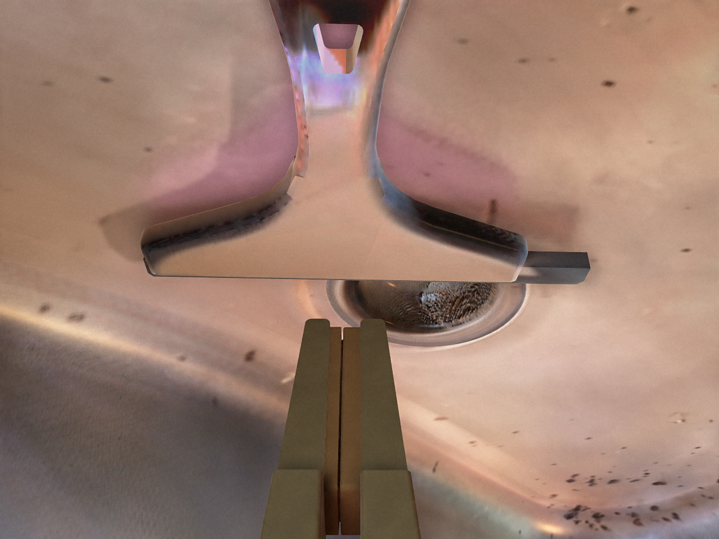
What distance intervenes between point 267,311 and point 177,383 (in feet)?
0.184

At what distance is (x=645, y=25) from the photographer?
0.260 m

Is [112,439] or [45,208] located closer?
[45,208]

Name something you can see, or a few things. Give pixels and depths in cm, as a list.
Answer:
- squeegee (331, 226): 30.4 cm

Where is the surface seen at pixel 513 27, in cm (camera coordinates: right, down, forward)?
(4.7, -7.4, 26.2)

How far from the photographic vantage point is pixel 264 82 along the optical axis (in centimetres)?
28.0

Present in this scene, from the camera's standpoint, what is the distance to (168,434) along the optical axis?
0.395 meters

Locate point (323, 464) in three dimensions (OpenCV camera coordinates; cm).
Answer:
(-0.5, 2.9, 12.7)

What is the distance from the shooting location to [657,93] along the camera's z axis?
0.928 feet

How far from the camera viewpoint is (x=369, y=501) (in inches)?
4.61

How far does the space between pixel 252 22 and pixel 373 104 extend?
0.044 m

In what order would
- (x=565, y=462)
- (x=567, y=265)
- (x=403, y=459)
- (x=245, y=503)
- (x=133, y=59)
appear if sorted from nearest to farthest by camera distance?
1. (x=403, y=459)
2. (x=133, y=59)
3. (x=567, y=265)
4. (x=245, y=503)
5. (x=565, y=462)

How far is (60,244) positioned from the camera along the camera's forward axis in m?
0.348

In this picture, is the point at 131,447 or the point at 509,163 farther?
the point at 131,447

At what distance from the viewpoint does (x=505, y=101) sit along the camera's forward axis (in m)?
0.290

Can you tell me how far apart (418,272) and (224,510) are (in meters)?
0.155

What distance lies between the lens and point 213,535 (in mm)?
387

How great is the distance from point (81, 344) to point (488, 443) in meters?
0.238
